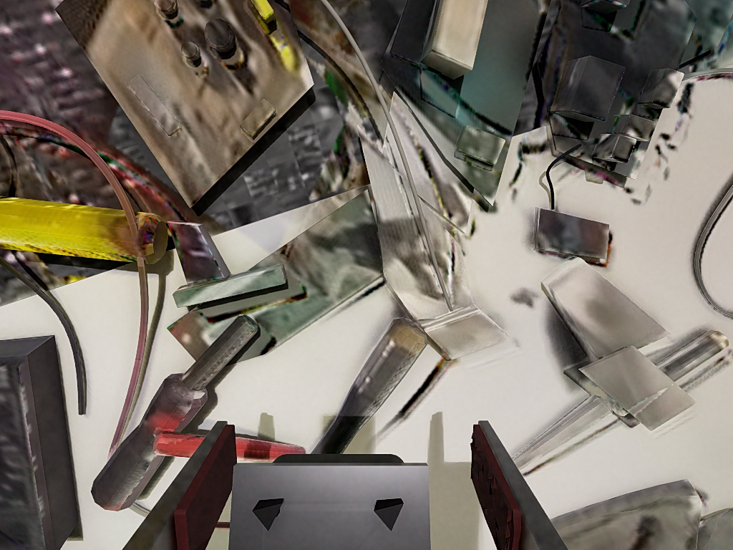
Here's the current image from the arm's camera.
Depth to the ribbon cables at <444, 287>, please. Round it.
21 cm

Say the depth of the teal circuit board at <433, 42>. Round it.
16 cm

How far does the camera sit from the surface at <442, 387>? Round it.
24 cm

